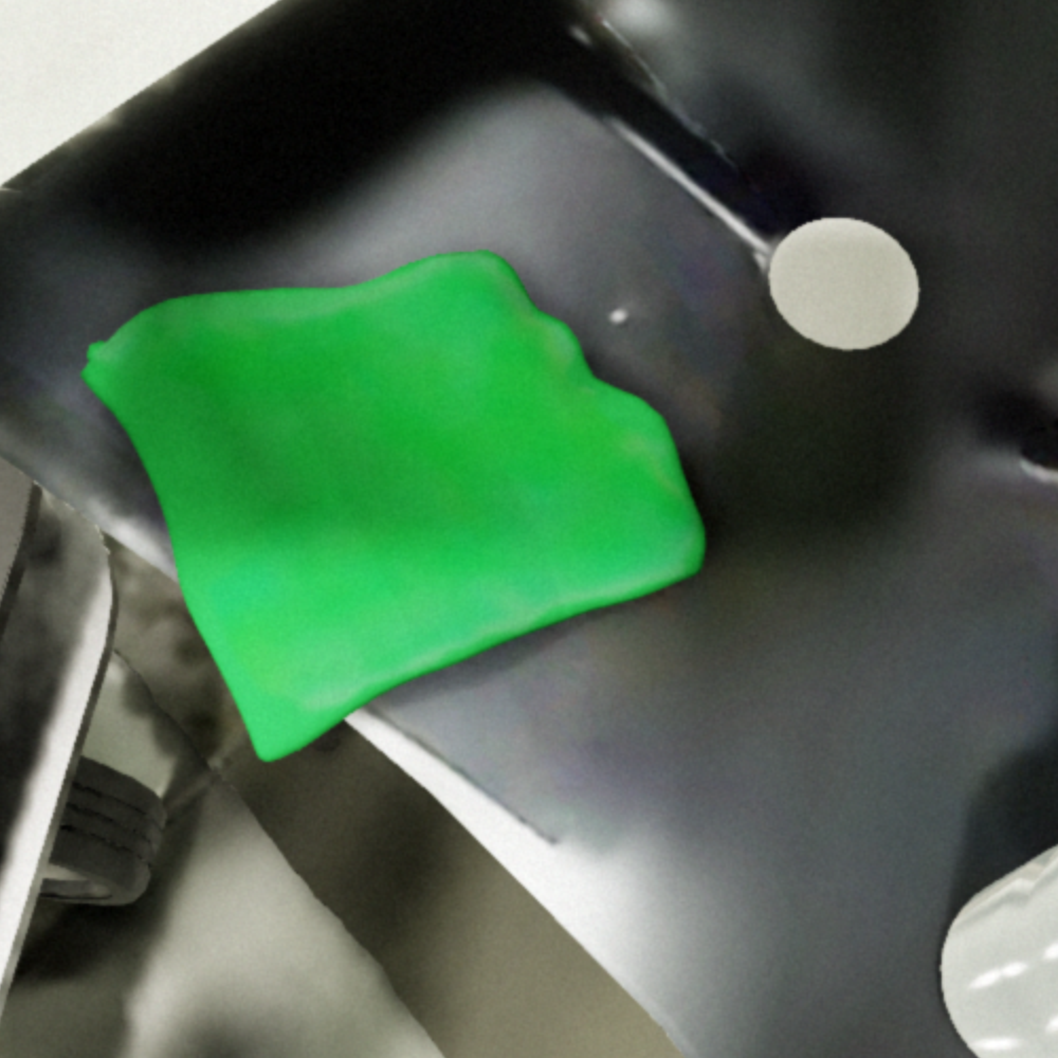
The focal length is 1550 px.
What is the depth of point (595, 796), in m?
0.353
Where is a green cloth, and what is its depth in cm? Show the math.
Position in the image: (352, 578)
Edge pixels: (173, 550), (589, 368)
Size in pixels = √((589 − 173)² + (550 − 368)²) = 454 px
True size ≈ 10.8 cm
Depth = focal length × true size ÷ size in pixels = 1550 × 10.8 ÷ 454 = 36.9 cm
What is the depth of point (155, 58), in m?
0.958
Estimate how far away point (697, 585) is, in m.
0.377
